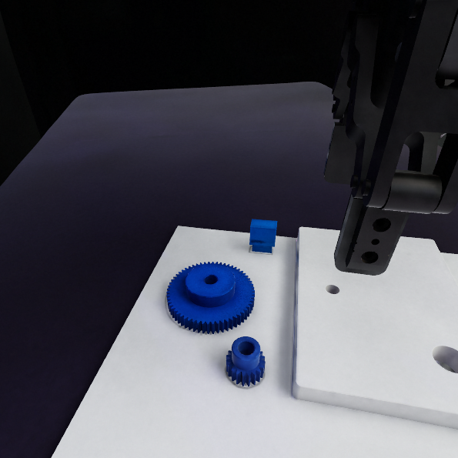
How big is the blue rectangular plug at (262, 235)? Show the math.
Physical size ≈ 2.8 cm
Opposite edges: (261, 252), (264, 220)
Apparent size = sqrt((264 - 261)^2 + (252 - 220)^2) = 32 px
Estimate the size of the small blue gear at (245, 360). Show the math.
Physical size ≈ 2.5 cm
Opposite edges: (245, 336), (245, 382)
Apparent size = 382 - 336 = 46 px
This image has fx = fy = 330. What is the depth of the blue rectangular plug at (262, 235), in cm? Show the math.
Distance from the camera = focal length * physical size / apparent size = 330 * 2.8 / 32 = 28.9 cm
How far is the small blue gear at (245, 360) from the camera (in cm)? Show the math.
Distance from the camera = focal length * physical size / apparent size = 330 * 2.5 / 46 = 17.9 cm
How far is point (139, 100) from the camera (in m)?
0.744
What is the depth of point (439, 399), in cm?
16.3
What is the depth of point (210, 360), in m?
0.199
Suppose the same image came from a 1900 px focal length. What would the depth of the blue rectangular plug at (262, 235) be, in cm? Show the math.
Distance from the camera = focal length * physical size / apparent size = 1900 * 2.8 / 32 = 166.2 cm
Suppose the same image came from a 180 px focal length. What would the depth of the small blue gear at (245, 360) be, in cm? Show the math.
Distance from the camera = focal length * physical size / apparent size = 180 * 2.5 / 46 = 9.8 cm
